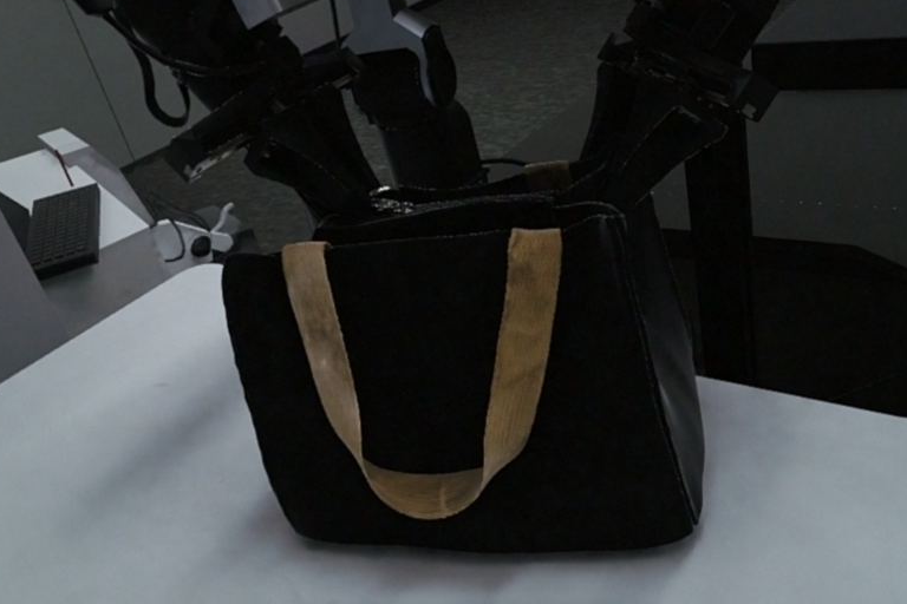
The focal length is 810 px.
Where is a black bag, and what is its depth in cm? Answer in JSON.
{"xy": [380, 407], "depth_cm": 45.9}
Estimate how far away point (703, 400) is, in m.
0.544
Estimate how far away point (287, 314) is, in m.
0.450
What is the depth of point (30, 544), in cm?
56.3
